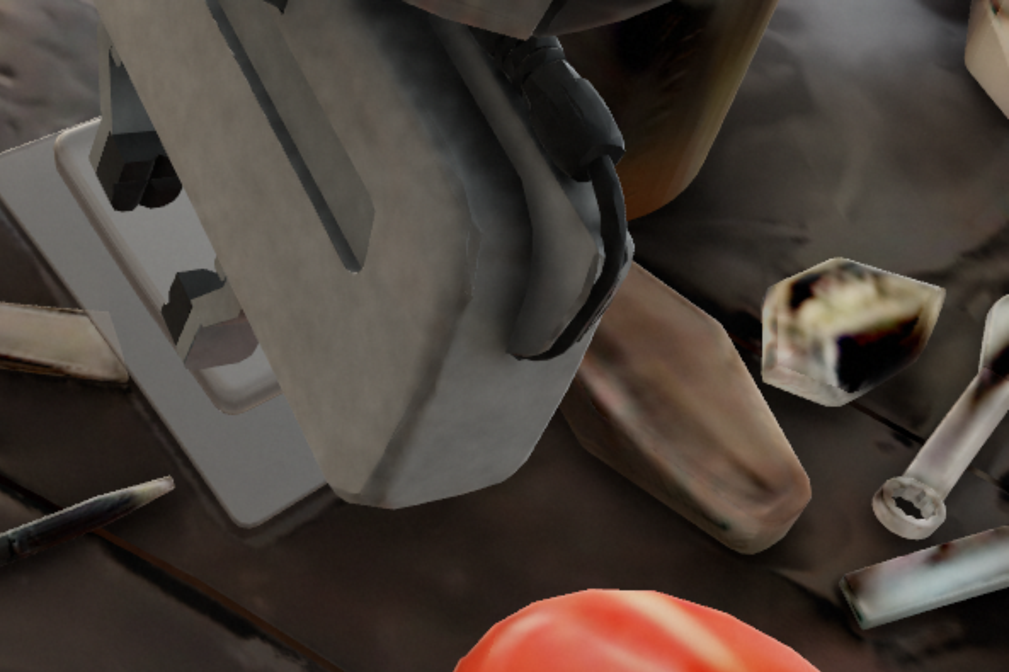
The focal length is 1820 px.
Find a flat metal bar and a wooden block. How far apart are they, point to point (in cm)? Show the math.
Flat metal bar: at (945, 565), depth ≈ 51.3 cm
Wooden block: at (672, 422), depth ≈ 50.6 cm
Difference in the image plane ≈ 8.8 cm
Depth difference = 51.3 − 50.6 = 0.7 cm
Straight-line distance = √(difference in the image plane² + depth difference²) = √(8.8² + 0.7²) = 8.8 cm
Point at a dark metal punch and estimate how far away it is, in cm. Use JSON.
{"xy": [131, 501], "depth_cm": 49.7}
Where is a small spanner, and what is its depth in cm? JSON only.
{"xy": [951, 439], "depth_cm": 53.5}
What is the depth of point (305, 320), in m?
0.327
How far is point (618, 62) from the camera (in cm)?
49.2
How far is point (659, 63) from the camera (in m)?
0.494
